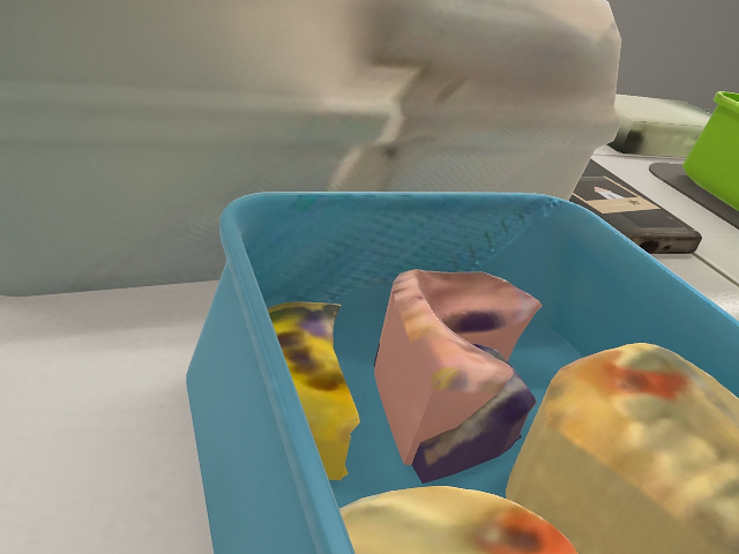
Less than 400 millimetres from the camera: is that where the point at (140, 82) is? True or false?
True
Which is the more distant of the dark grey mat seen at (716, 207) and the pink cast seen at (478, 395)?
The dark grey mat
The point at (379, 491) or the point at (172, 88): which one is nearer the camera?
The point at (379, 491)
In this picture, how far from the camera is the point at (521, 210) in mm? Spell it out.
Two hundred ten millimetres
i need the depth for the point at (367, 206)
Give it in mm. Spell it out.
One hundred eighty-seven millimetres
